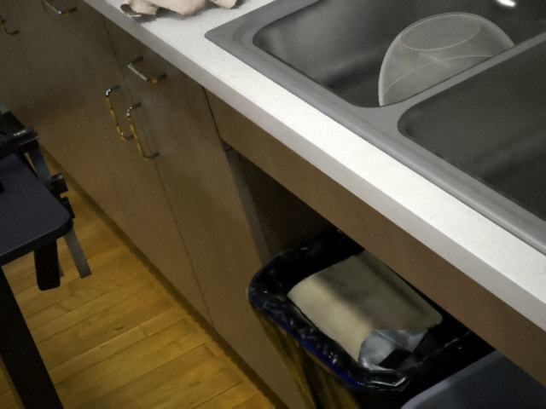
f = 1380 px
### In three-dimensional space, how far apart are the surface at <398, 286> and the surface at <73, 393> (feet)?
3.3 feet.

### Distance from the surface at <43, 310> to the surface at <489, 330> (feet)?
6.0 feet.

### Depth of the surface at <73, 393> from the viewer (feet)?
9.1 feet.

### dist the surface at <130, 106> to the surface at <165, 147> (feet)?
0.3 feet.

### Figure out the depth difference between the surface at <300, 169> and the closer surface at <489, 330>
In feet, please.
1.0 feet.

